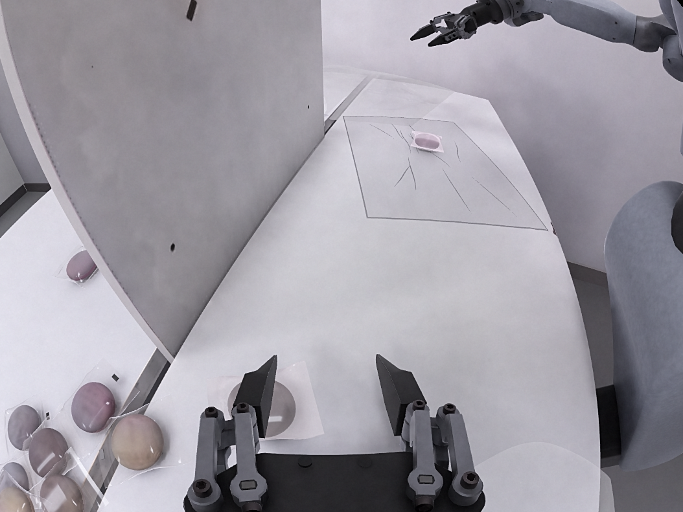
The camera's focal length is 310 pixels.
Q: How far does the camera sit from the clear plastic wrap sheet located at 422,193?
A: 42.6 centimeters
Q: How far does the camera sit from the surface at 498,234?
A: 37.6 centimeters
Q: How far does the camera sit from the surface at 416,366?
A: 24.5 centimeters
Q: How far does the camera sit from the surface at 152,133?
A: 16.5 centimeters
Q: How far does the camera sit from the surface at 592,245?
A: 114.9 centimeters
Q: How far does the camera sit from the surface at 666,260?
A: 14.9 centimeters
